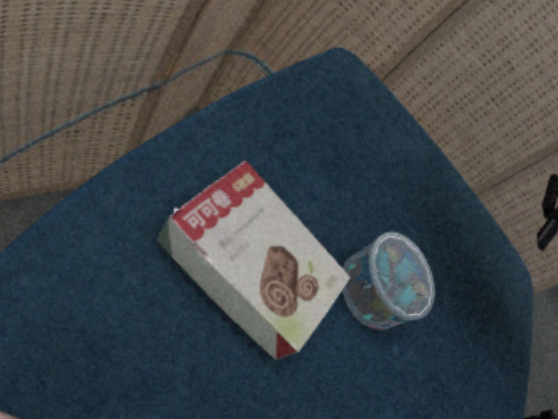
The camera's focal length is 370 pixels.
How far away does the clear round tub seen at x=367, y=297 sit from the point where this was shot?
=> 36.8 centimeters
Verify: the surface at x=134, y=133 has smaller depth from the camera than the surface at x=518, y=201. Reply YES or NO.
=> YES
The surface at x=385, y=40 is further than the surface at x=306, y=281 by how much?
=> 62.0 centimeters
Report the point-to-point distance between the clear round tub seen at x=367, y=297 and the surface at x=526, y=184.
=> 100.2 centimeters
